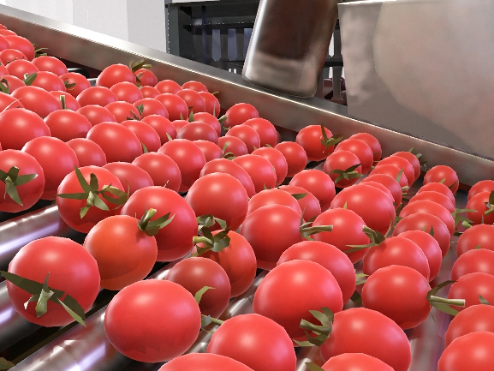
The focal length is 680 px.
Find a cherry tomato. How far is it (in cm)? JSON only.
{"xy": [139, 320], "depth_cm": 19.2}
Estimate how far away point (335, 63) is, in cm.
78.5
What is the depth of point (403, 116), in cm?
53.3
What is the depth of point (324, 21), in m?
0.549
